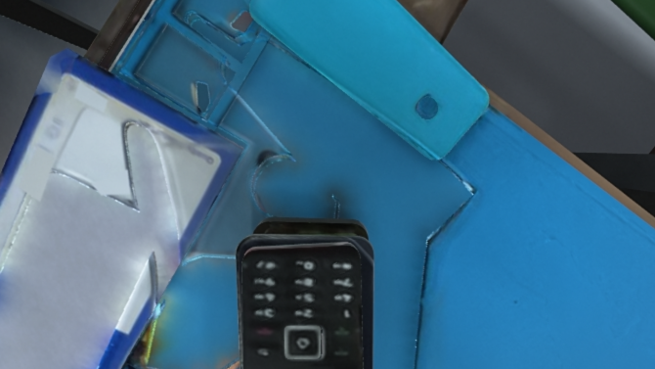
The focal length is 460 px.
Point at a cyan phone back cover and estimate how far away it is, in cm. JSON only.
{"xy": [343, 14], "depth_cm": 23.2}
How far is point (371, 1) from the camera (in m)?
0.232
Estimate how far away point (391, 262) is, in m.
0.257
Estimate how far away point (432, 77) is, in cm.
23.8
